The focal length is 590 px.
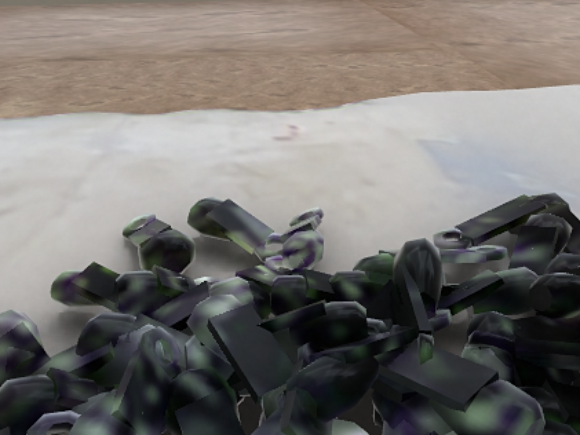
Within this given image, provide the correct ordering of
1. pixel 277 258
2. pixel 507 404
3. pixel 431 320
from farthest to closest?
pixel 277 258 → pixel 431 320 → pixel 507 404

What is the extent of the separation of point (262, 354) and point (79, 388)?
0.99 inches

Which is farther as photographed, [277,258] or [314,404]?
[277,258]

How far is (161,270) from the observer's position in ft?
0.352

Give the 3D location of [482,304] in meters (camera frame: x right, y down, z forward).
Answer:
(0.032, 0.015, 0.099)

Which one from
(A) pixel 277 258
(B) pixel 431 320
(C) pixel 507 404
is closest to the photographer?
(C) pixel 507 404

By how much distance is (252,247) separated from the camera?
0.398ft

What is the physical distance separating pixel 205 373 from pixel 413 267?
3.6 cm

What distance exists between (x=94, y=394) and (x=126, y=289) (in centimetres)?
2.1

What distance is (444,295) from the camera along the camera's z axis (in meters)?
0.104

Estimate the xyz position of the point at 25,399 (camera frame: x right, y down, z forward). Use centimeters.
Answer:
(-3.4, 2.3, 7.9)

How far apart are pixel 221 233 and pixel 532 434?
73 millimetres

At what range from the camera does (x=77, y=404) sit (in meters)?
0.082

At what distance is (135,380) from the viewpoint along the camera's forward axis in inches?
3.09

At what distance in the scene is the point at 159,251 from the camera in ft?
0.378

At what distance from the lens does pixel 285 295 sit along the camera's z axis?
101mm

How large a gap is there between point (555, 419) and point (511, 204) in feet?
0.199

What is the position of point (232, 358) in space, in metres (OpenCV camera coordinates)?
(-0.008, 0.019, 0.084)

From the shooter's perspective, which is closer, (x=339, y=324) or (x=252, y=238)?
(x=339, y=324)

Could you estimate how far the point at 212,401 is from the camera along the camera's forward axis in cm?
8.2

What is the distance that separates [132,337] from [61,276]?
2.6cm

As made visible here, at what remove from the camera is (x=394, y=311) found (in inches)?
3.83

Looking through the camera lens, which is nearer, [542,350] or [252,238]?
[542,350]
